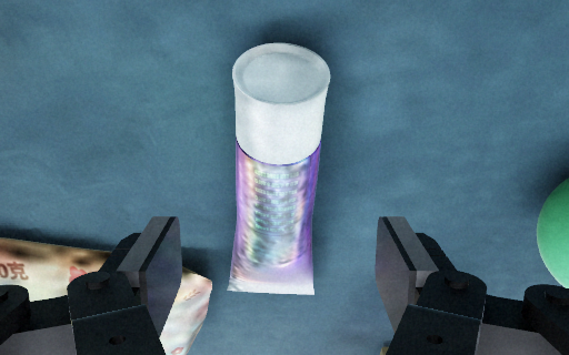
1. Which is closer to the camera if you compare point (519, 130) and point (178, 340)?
point (519, 130)
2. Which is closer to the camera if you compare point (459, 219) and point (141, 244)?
point (141, 244)
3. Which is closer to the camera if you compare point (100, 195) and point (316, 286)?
point (100, 195)
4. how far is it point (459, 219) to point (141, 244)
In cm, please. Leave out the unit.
19.2
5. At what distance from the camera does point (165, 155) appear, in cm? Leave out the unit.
23.9
